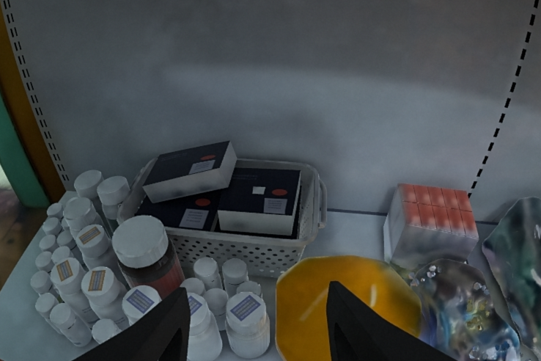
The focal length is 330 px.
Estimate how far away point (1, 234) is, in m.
0.72
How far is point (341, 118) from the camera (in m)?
0.40
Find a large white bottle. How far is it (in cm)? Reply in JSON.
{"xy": [244, 348], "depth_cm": 32.6}
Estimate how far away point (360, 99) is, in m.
0.38
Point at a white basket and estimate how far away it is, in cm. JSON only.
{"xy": [308, 175], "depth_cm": 45.2}
